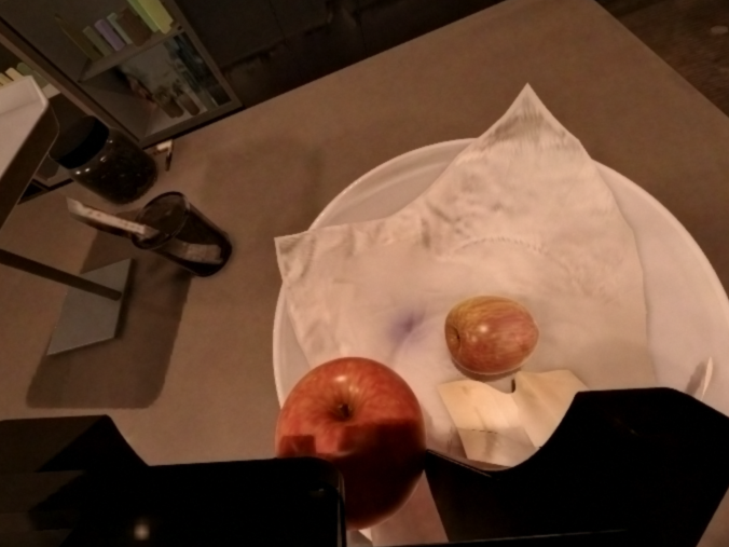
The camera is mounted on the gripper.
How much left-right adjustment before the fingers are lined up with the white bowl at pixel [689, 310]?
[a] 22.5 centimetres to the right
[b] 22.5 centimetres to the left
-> [a] 22.5 centimetres to the right
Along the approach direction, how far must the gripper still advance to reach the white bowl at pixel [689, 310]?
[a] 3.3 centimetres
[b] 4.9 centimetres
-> [b] 4.9 centimetres
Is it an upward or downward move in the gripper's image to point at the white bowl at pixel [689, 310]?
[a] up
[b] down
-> [a] up
